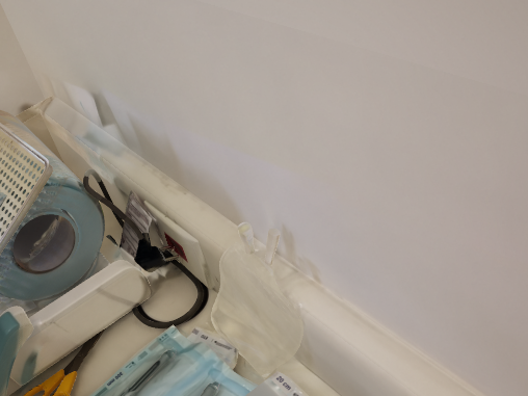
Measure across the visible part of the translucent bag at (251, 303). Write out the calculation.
Actual size ≈ 14.4 cm
Edges: (237, 242), (269, 374)
Size in the image = √((269 − 237)² + (374 − 242)²) = 136 px
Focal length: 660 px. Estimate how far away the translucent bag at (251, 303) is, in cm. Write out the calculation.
Depth = focal length × actual size ÷ size in the image = 660 × 14.4 ÷ 136 = 69.9 cm
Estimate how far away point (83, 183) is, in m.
0.787
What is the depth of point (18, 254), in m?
0.828
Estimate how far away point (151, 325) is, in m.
0.785
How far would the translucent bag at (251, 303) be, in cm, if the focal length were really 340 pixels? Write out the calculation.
Depth = focal length × actual size ÷ size in the image = 340 × 14.4 ÷ 136 = 36.0 cm
